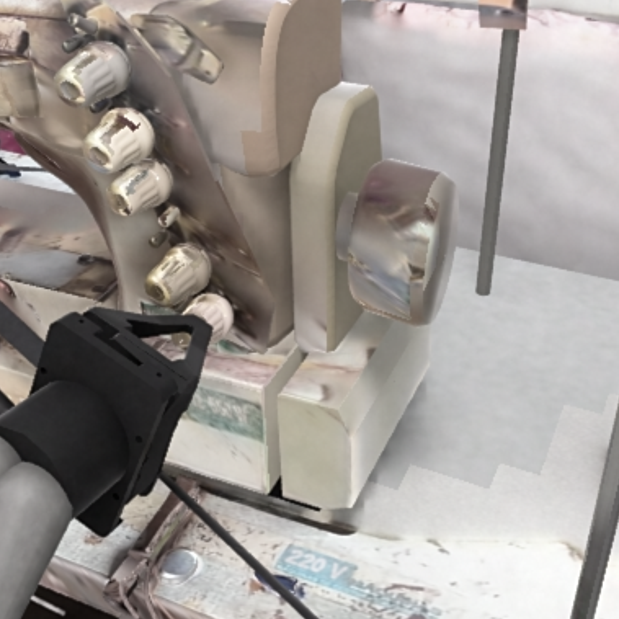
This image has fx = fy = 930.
Compute the norm of the vector from the dark grey strip seen at (258, 565) to the handwheel seen at (376, 232). [m]
The handwheel seen at (376, 232) lies at a distance from the dark grey strip seen at (258, 565) of about 0.197 m.
How far is the spot at pixel (497, 147) away from the tension dial seen at (126, 146) in m?
A straight line from the spot at pixel (497, 147) to the tension dial seen at (126, 146) would be 0.407 m long.
Find the depth of the dark grey strip seen at (258, 565). [m]
The distance from the camera to the dark grey strip seen at (258, 565) comes out to 0.521 m.
The spot at pixel (507, 103) — depth in m?
Measured from the camera, the spot at pixel (507, 103) is 0.777 m away.
Please tell me the depth of the handwheel seen at (376, 232) as seen from the camera. [m]
The distance from the camera to the handwheel seen at (376, 232) comes out to 0.518 m.
